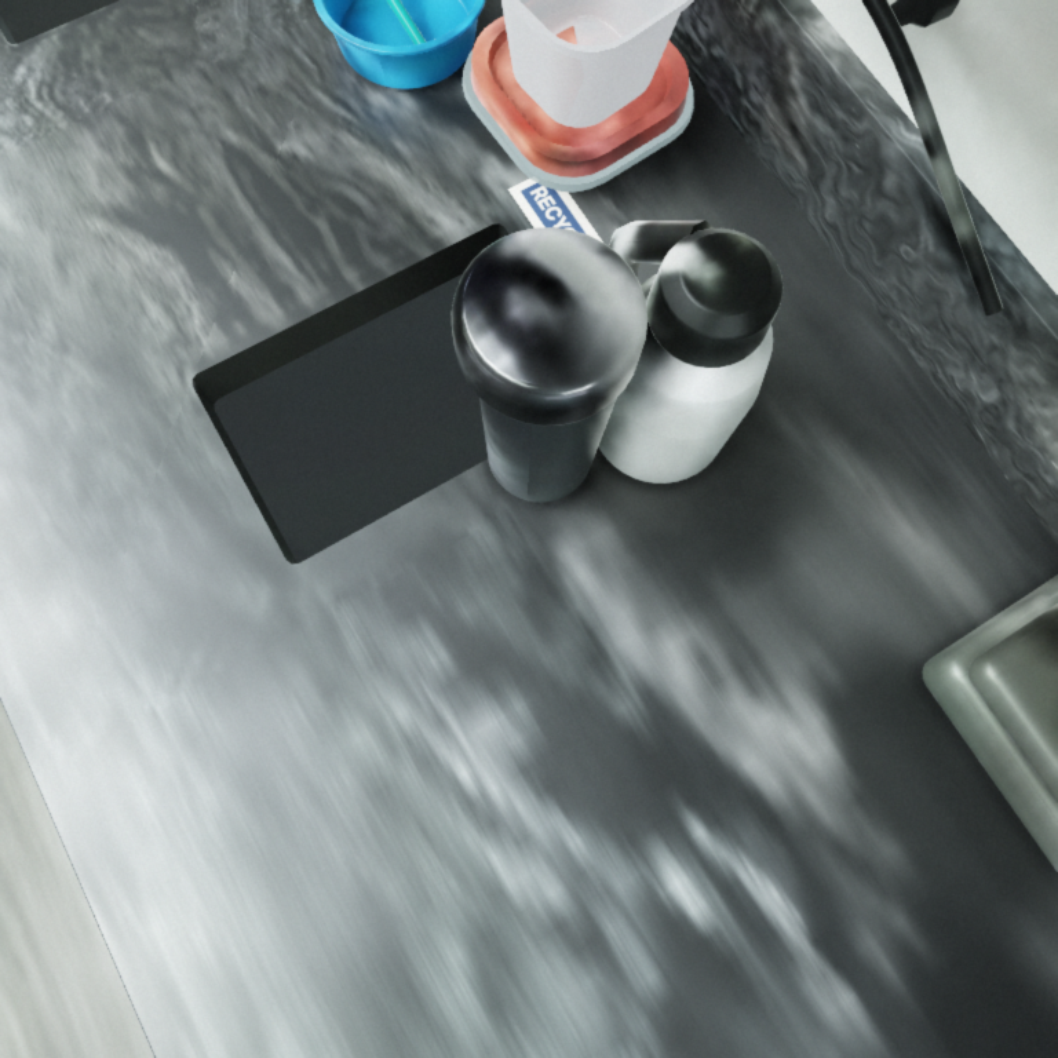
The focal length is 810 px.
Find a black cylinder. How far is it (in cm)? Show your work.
Pixel: (558, 327)
Endpoints: (451, 319), (618, 396)
Span in the image = sqrt((618 - 451)^2 + (396 - 319)^2) = 184 px
Physical span ≈ 7.8 cm
Depth = focal length * physical span / span in the image = 810 * 7.8 / 184 = 34.3 cm
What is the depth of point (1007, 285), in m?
0.438
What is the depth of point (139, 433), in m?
0.512
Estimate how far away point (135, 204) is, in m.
0.554
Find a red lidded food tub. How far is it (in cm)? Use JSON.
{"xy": [510, 110], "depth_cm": 51.0}
